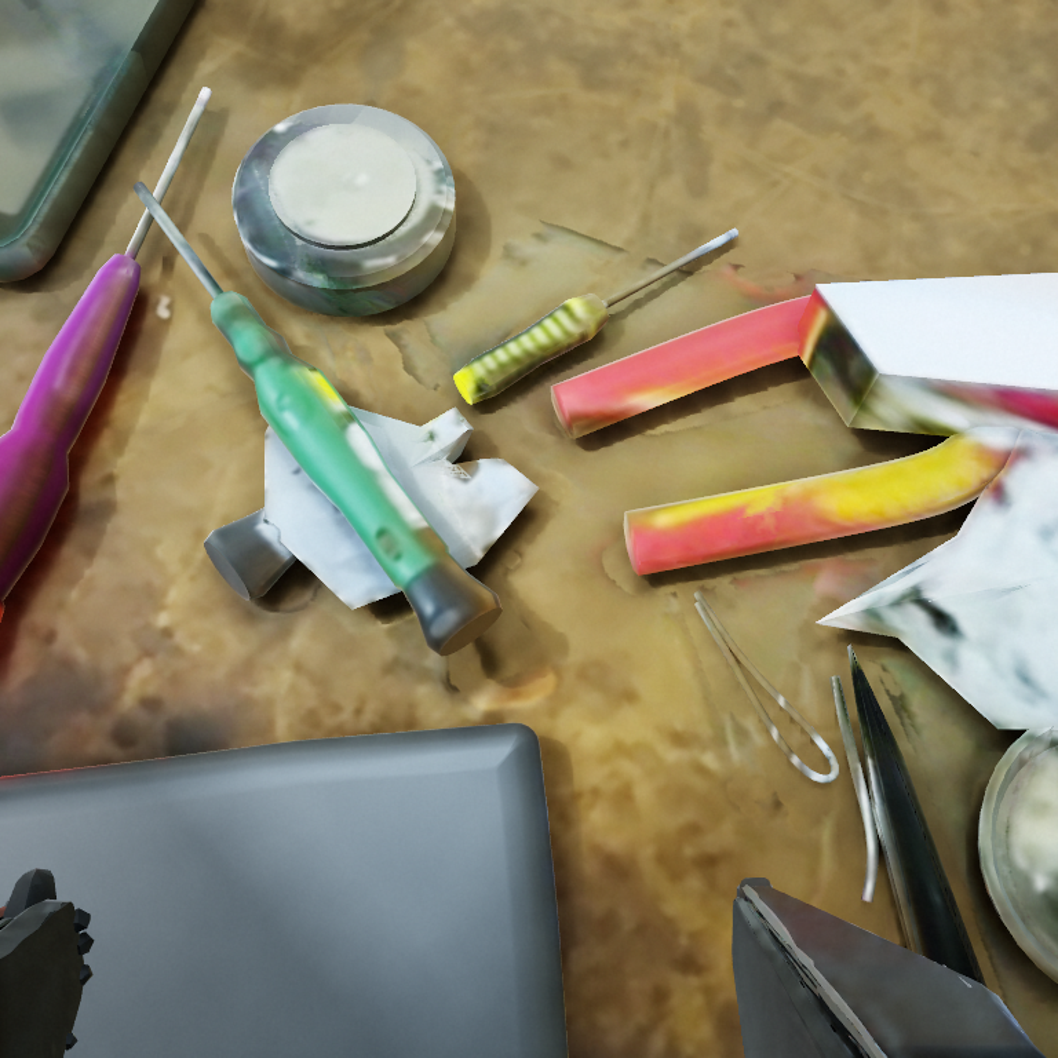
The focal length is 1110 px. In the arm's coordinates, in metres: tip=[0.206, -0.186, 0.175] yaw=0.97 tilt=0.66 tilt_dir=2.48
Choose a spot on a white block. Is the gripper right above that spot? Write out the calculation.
White block: at (958, 379)
Spot straight below the gripper: (444, 929)
Error right in the picture ≈ 0.109 m
Error up in the picture ≈ 0.112 m
Picture right, in the arm's axes = (cos(yaw), sin(yaw)) = (cos(0.97), sin(0.97)) = (0.565, 0.825)
Picture up, in the arm's axes = (-sin(yaw), cos(yaw)) = (-0.825, 0.565)
Move = error right × picture right + error up × picture up = 0.109 × (0.565, 0.825) + 0.112 × (-0.825, 0.565) = (-0.031, 0.153) m
Target = tip + move = (0.206, -0.186) + (-0.031, 0.153) = (0.175, -0.033) m
Distance to move = √((-0.031)² + 0.153²) = 0.156 m
Lined up (within 0.02 m)? 0.156 ≥ 0.02, so no
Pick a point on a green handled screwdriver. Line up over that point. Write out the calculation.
Green handled screwdriver: at (453, 593)
Spot straight below the gripper: (444, 929)
Error right in the picture ≈ 0.001 m
Error up in the picture ≈ 0.064 m
Picture right, in the arm's axes = (cos(yaw), sin(yaw)) = (cos(0.97), sin(0.97)) = (0.565, 0.825)
Picture up, in the arm's axes = (-sin(yaw), cos(yaw)) = (-0.825, 0.565)
Move = error right × picture right + error up × picture up = 0.001 × (0.565, 0.825) + 0.064 × (-0.825, 0.565) = (-0.052, 0.037) m
Target = tip + move = (0.206, -0.186) + (-0.052, 0.037) = (0.154, -0.149) m
Distance to move = √((-0.052)² + 0.037²) = 0.064 m
Lined up to begin with (within 0.02 m)? 0.064 ≥ 0.02, so no
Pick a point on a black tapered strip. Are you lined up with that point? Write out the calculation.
Black tapered strip: at (909, 871)
Spot straight below the gripper: (444, 929)
Error right in the picture ≈ 0.098 m
Error up in the picture ≈ 0.011 m
Picture right, in the arm's axes = (cos(yaw), sin(yaw)) = (cos(0.97), sin(0.97)) = (0.565, 0.825)
Picture up, in the arm's axes = (-sin(yaw), cos(yaw)) = (-0.825, 0.565)
Move = error right × picture right + error up × picture up = 0.098 × (0.565, 0.825) + 0.011 × (-0.825, 0.565) = (0.046, 0.087) m
Target = tip + move = (0.206, -0.186) + (0.046, 0.087) = (0.252, -0.099) m
Distance to move = √(0.046² + 0.087²) = 0.098 m
Lined up (within 0.02 m)? 0.098 ≥ 0.02, so no
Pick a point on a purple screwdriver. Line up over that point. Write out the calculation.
Purple screwdriver: at (59, 400)
Spot straight below the gripper: (444, 929)
Error right in the picture ≈ -0.088 m
Error up in the picture ≈ 0.111 m
Picture right, in the arm's axes = (cos(yaw), sin(yaw)) = (cos(0.97), sin(0.97)) = (0.565, 0.825)
Picture up, in the arm's axes = (-sin(yaw), cos(yaw)) = (-0.825, 0.565)
Move = error right × picture right + error up × picture up = -0.088 × (0.565, 0.825) + 0.111 × (-0.825, 0.565) = (-0.141, -0.010) m
Target = tip + move = (0.206, -0.186) + (-0.141, -0.010) = (0.065, -0.196) m
Distance to move = √((-0.141)² + (-0.010)²) = 0.141 m
Lined up to begin with (within 0.02 m)? 0.141 ≥ 0.02, so no
